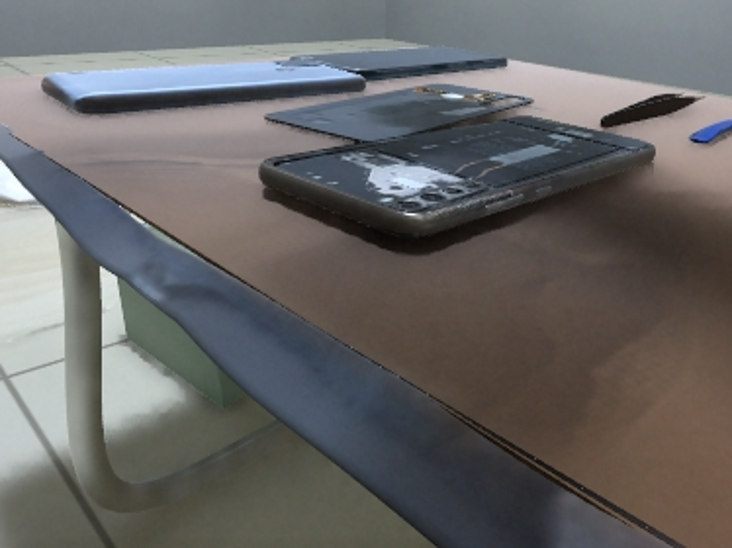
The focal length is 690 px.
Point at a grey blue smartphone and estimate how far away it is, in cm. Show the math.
Location: (200, 83)
Endpoints: (49, 95), (361, 77)
Span in the image = sqrt((361 - 49)**2 + (95 - 77)**2) = 313 px
Physical span ~ 16.5 cm
Distance from the camera = focal length * physical span / span in the image = 690 * 16.5 / 313 = 36.4 cm
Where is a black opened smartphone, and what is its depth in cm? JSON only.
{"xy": [562, 157], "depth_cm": 26.8}
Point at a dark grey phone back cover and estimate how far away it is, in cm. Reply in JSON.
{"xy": [406, 106], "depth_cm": 37.2}
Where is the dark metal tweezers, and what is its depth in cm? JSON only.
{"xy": [635, 114], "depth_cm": 37.6}
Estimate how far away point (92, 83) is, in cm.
34.6
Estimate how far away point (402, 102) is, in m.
0.38
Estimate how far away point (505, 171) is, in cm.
24.6
